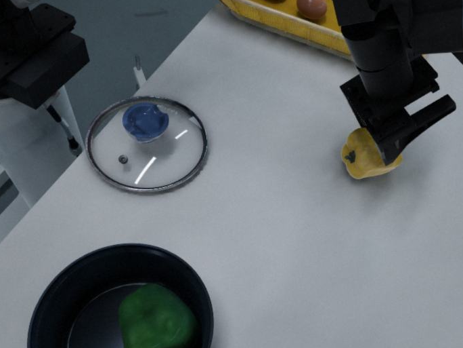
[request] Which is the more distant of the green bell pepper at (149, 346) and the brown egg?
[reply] The brown egg.
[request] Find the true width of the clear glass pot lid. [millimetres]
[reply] 172 mm.
